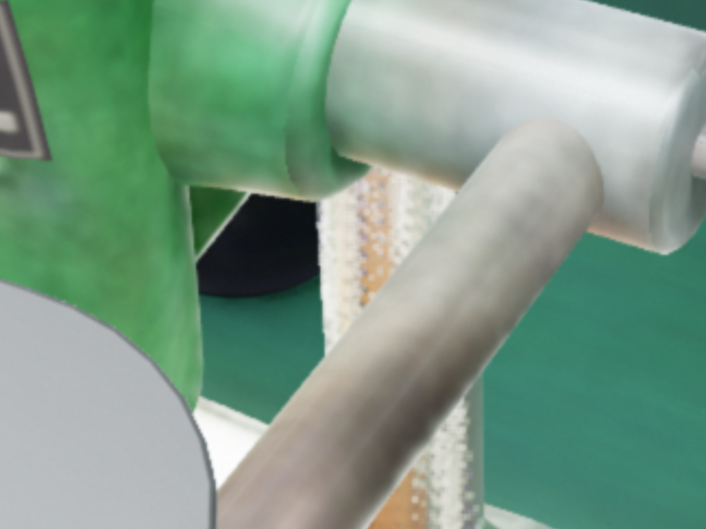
measured depth of the surface at (604, 358) ... 671 millimeters.
the surface at (534, 484) depth estimate ... 639 millimeters.
the surface at (563, 255) camera depth ... 302 millimeters.
